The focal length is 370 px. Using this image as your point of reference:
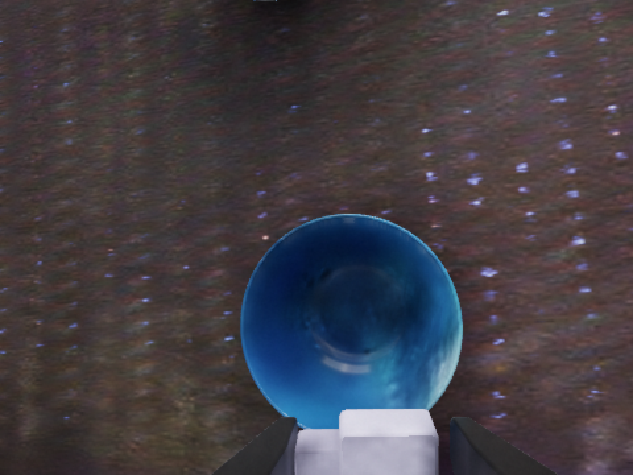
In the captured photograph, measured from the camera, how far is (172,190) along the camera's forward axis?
226 mm

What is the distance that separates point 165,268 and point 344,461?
17.4cm

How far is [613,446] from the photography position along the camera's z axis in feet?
0.545

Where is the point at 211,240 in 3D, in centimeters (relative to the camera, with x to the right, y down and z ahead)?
(-6.0, 0.2, 21.8)

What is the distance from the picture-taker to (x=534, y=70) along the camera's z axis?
18.7 cm

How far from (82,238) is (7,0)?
172mm

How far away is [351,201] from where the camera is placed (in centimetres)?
20.2

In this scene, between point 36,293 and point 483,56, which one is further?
point 36,293

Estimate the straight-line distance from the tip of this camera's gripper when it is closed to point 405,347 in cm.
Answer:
10.0

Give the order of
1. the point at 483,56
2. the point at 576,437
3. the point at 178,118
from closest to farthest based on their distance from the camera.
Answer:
the point at 576,437 → the point at 483,56 → the point at 178,118

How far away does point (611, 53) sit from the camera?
180mm

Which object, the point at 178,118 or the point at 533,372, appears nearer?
the point at 533,372

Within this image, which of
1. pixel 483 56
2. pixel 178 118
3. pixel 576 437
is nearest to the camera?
pixel 576 437

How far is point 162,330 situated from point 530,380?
7.90 inches

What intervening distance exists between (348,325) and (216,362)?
0.078 meters

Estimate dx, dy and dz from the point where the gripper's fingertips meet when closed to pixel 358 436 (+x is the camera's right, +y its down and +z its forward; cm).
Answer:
(-0.5, -0.5, -0.8)

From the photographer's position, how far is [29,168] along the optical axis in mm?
249

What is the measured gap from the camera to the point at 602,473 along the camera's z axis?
166 mm

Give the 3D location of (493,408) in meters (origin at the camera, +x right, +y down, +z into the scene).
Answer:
(0.090, 0.086, 0.179)

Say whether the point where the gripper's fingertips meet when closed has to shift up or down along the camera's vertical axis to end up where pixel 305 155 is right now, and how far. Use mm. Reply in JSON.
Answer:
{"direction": "up", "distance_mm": 95}

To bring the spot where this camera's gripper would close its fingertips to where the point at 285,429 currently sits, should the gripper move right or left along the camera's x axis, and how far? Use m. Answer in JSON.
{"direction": "left", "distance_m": 0.020}

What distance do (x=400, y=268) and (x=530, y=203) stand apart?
0.077 meters

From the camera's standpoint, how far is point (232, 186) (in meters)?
0.218

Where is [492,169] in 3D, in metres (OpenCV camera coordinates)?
(0.094, -0.036, 0.188)

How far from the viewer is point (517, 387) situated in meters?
0.177

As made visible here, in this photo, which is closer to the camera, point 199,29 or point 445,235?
point 445,235

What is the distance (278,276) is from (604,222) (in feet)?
0.541
